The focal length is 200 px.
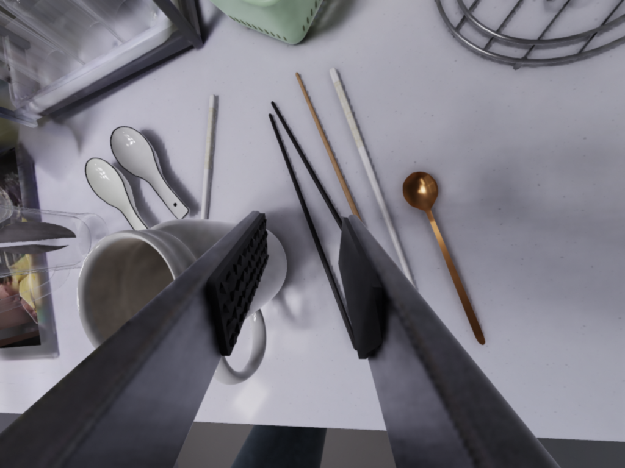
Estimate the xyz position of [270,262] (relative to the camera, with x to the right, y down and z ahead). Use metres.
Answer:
(-0.033, 0.022, 0.155)

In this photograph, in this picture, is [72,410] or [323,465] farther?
[323,465]

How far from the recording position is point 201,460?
1.202 meters

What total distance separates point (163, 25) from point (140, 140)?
115 mm

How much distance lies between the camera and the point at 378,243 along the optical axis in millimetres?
62

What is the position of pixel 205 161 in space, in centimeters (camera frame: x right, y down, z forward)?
(-11.2, -7.6, 21.0)

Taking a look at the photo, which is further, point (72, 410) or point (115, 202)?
point (115, 202)

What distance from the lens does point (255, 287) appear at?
0.240 ft

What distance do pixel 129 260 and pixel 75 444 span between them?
0.134 metres

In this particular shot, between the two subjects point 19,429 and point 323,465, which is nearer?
point 19,429

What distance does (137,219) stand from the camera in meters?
0.224

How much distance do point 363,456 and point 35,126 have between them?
1.561 m

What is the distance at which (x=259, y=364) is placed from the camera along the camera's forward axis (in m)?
0.146

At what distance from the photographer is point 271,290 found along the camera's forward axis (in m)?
0.163

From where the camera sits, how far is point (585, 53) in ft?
0.444

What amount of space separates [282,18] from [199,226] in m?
0.172

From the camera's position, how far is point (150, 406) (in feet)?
0.095
